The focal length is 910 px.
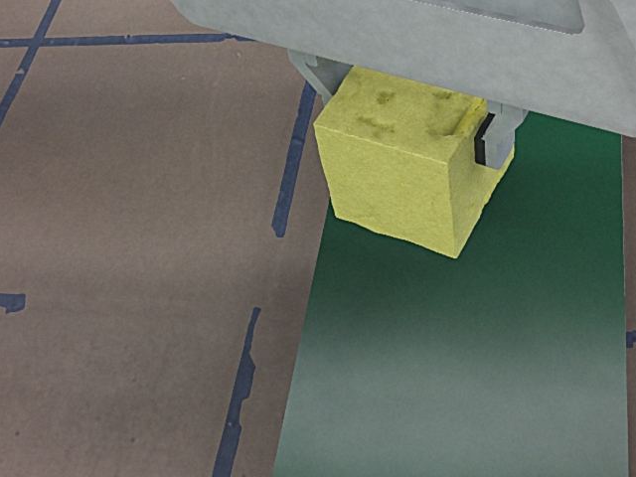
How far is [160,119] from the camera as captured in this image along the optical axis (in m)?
0.65

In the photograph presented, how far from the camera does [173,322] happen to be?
0.55 metres

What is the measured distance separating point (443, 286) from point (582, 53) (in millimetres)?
183

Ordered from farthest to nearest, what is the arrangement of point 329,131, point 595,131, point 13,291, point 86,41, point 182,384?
point 86,41 > point 13,291 > point 182,384 > point 595,131 > point 329,131

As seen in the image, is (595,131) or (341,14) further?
(595,131)

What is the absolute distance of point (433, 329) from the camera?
428mm

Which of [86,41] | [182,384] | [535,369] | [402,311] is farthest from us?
[86,41]

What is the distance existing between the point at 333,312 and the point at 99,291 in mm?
192

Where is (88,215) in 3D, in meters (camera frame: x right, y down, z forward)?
(-0.154, -0.016, 0.609)

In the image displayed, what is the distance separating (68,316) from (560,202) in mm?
304

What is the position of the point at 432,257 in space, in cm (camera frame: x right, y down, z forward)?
(5.7, 1.0, 45.2)

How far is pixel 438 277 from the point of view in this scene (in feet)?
1.46

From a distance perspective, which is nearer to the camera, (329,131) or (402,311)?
(329,131)

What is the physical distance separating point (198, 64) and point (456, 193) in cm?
37.3

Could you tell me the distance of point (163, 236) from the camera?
586mm

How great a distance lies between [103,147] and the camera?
2.114 ft

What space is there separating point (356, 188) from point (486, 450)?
0.13 meters

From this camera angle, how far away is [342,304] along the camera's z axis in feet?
1.46

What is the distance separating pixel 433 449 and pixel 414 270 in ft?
0.31

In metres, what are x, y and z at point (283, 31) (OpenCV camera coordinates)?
(-0.013, -0.078, 0.343)

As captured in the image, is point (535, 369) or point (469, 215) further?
point (535, 369)

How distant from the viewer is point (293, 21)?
336mm

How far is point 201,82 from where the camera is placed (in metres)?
0.67
